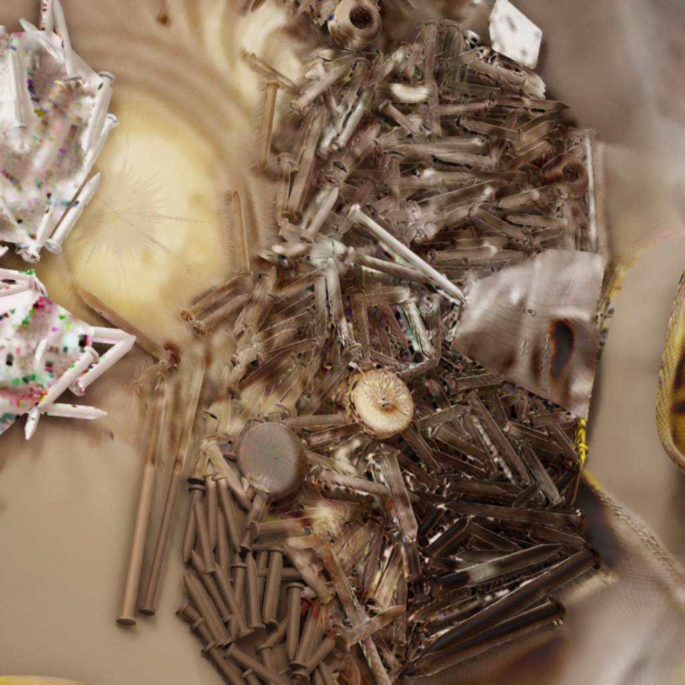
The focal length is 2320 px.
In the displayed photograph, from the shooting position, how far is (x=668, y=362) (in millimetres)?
496

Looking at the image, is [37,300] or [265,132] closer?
[37,300]

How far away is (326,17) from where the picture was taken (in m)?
0.528

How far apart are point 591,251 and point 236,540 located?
0.121m

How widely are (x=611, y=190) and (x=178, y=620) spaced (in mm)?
157

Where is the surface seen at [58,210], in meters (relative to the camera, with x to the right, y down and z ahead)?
(-0.058, -0.027, 0.476)

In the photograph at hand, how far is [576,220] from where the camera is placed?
0.539m

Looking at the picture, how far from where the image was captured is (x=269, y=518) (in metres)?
0.478

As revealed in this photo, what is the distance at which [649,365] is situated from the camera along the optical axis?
0.530m

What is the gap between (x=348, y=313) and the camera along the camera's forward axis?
505 millimetres

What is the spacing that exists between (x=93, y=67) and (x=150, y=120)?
1.7 cm

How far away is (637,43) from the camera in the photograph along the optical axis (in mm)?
559

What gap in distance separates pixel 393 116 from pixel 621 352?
7.5 centimetres

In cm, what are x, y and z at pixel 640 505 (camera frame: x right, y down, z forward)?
(6.6, 3.6, 51.3)

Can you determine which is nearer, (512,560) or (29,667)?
(29,667)

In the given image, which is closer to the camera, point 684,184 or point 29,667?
point 29,667

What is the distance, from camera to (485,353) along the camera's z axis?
0.512m
